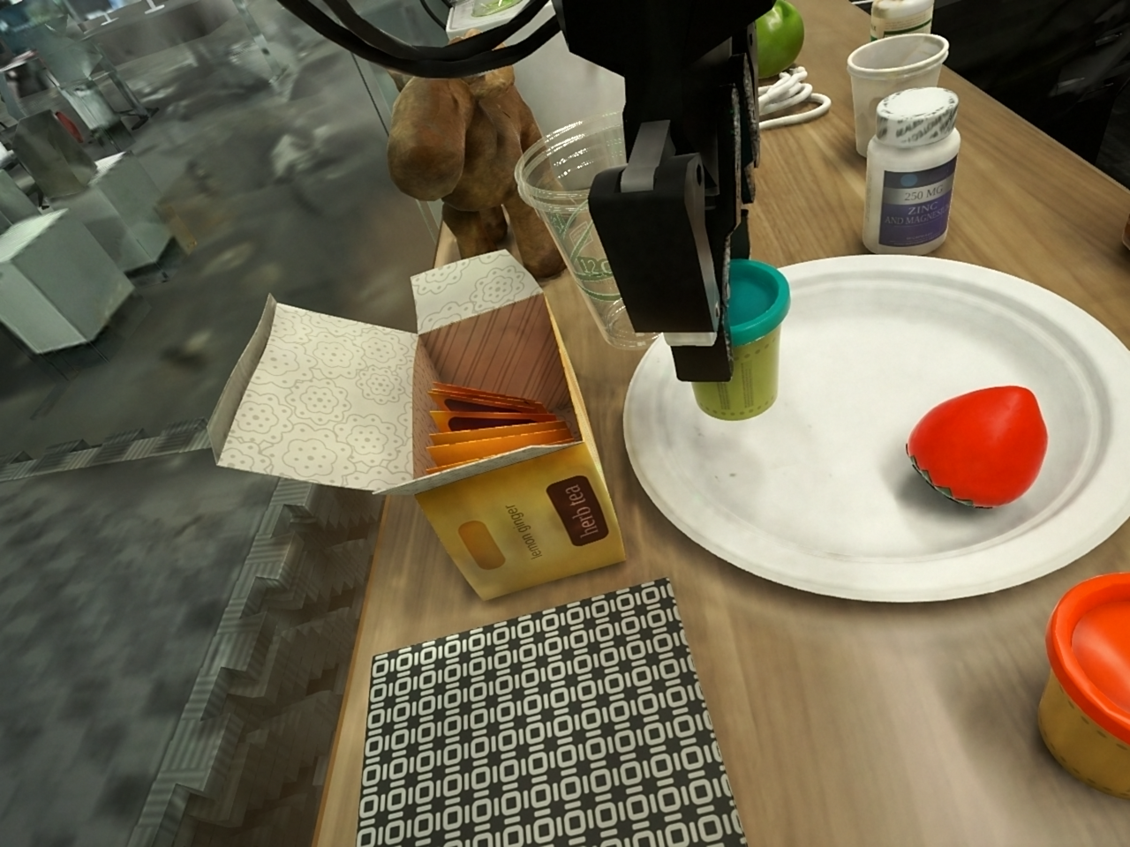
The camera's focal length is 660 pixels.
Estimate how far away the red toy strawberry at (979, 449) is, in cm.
25.2
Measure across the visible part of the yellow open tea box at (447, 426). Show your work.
Actual size ≈ 11.9 cm
Opposite edges: (273, 476), (579, 389)
Size in the image = sqrt((579 - 273)^2 + (476 - 389)^2) = 318 px
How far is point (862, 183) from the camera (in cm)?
46.8
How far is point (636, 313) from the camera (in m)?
0.207
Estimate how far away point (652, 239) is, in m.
0.179
